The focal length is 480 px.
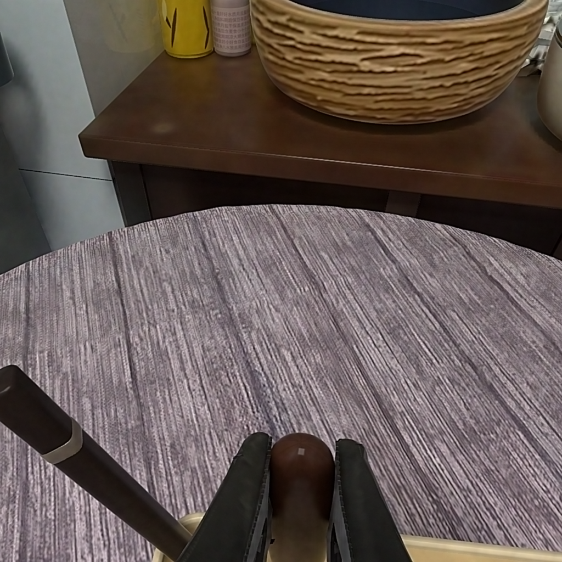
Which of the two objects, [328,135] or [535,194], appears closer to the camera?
[535,194]

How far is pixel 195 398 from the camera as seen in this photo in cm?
35.8

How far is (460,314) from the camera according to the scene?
426mm

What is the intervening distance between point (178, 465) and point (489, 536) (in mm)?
201

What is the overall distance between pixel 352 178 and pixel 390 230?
14.5cm

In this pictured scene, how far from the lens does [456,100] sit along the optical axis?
60.4 centimetres

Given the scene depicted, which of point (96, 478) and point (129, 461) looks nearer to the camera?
point (96, 478)

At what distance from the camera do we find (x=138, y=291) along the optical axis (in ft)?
1.443

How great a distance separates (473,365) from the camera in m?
0.387

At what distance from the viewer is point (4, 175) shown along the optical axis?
0.780 metres

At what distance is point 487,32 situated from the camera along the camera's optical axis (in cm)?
54.3

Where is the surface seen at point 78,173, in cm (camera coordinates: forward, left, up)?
(80.2, 33.7, 17.9)

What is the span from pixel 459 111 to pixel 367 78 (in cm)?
14.2

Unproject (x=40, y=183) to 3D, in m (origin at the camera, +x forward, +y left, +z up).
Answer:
(0.834, 0.416, 0.168)

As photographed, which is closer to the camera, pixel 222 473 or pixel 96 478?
pixel 96 478

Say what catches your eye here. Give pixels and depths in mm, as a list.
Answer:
- black chopstick (111,480): 111 mm

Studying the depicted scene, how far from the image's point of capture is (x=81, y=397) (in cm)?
36.0

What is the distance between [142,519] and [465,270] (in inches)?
16.20
